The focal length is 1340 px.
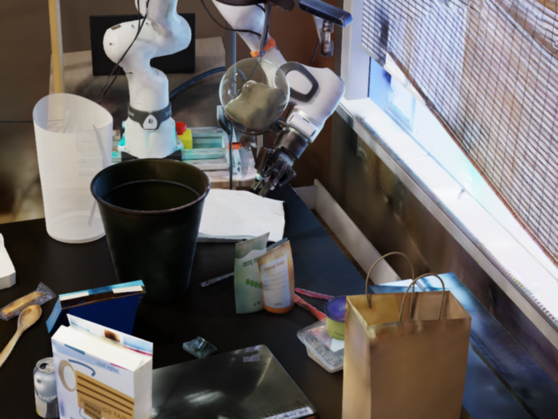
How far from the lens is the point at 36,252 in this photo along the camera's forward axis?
11.102ft

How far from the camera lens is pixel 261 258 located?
9.907 ft

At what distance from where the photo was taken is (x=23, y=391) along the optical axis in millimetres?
2851

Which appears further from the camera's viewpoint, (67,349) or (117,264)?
(117,264)

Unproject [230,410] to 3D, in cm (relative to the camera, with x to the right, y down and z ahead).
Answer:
(-9.9, 41.3, 276.2)

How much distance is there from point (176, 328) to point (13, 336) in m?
0.367

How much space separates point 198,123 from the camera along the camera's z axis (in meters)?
4.138

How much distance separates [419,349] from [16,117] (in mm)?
2447

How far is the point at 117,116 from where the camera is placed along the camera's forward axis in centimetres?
417.3

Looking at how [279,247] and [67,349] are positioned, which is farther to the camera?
[279,247]

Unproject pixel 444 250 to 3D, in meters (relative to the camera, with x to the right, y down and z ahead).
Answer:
(0.532, 0.132, 4.304)

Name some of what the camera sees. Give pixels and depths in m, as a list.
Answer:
- black bin (154,242): 3.063 m
- brown paper bag (402,379): 2.659 m
- orange-red strip (319,313): 3.136 m
- printed food box (109,372): 2.467 m
- wooden spoon (25,322): 3.083 m

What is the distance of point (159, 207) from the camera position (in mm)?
3275

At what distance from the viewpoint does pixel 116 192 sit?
10.571 feet

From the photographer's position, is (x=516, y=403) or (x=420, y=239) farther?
(x=420, y=239)

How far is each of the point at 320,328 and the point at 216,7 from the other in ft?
6.769

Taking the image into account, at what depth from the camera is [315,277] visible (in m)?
3.298

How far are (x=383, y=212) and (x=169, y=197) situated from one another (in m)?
1.623
